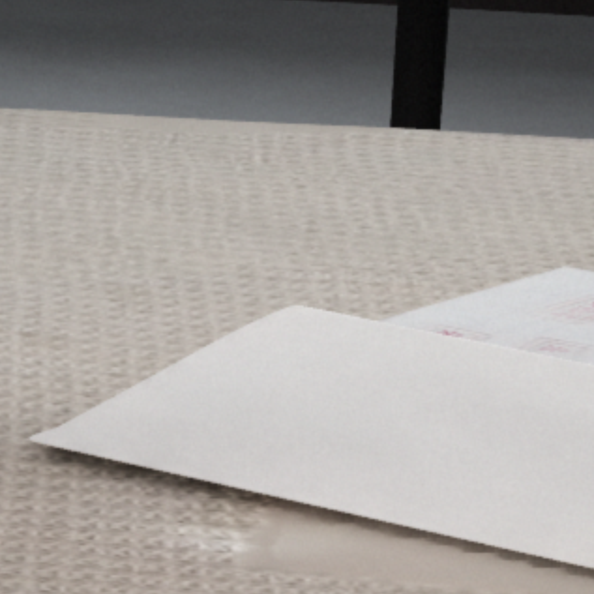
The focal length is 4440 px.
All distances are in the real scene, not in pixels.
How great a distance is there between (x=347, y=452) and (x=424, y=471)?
0.074 ft

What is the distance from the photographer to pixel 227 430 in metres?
1.07

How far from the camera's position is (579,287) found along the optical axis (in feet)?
4.12

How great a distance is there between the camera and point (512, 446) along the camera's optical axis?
1.06 meters

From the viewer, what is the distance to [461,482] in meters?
1.04

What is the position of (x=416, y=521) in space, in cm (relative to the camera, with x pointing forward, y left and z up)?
(101.3, -2.7, -5.1)

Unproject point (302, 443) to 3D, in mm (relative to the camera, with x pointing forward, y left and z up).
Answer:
(1063, -1, -35)

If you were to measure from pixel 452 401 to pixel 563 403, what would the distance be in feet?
0.09

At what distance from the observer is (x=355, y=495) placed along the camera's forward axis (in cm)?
103.0

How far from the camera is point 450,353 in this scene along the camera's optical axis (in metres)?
1.12

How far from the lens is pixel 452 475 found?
3.413ft

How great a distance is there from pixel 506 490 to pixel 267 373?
10.1cm

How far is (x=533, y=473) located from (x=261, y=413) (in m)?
0.08

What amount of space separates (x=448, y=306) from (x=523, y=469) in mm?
185

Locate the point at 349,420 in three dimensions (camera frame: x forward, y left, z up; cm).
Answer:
(107.7, -1.3, -3.0)

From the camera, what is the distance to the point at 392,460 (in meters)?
1.05

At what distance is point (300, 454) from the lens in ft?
3.47

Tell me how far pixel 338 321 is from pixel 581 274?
146mm
